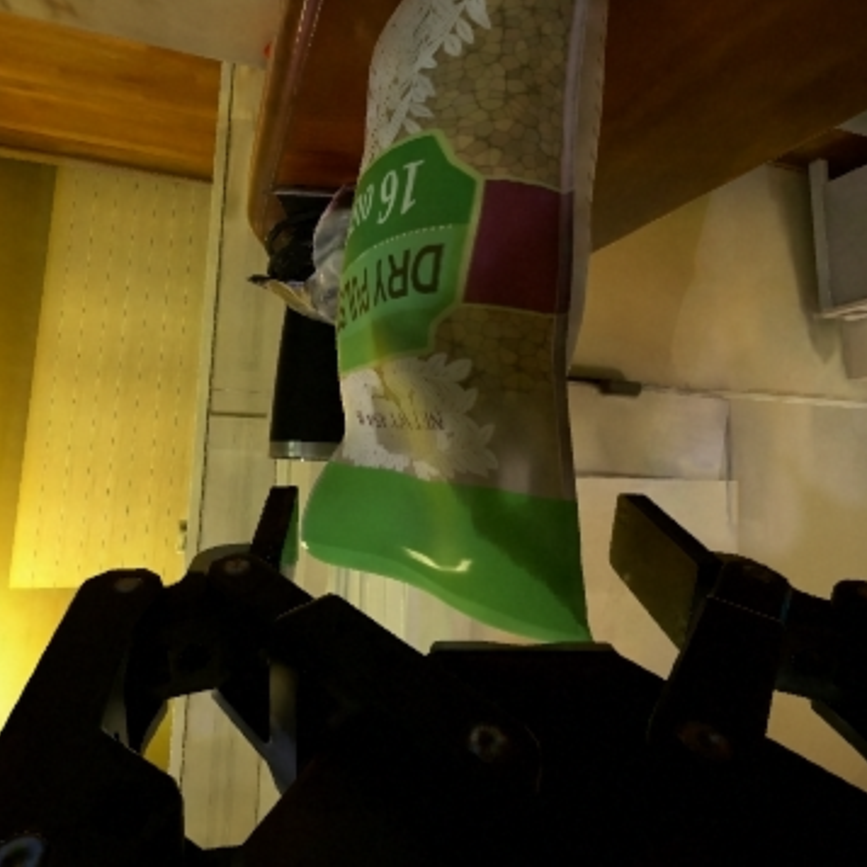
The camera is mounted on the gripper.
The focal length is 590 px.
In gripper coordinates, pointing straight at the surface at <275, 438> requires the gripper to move down.
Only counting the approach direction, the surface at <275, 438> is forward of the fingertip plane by 12.1 inches.
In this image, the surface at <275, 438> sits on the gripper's left.
